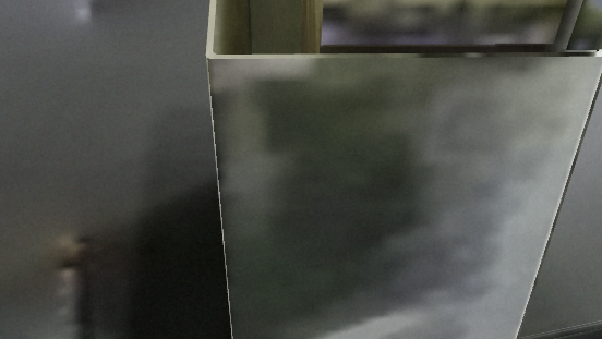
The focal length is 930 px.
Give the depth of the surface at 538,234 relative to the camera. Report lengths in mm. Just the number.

175

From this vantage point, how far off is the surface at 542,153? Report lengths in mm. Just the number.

158

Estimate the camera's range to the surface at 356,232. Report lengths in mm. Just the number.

173

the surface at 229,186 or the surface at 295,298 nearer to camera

surface at 229,186

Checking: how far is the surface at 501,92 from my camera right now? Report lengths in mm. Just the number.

148

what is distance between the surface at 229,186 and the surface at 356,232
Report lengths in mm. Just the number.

26

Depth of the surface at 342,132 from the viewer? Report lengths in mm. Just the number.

154

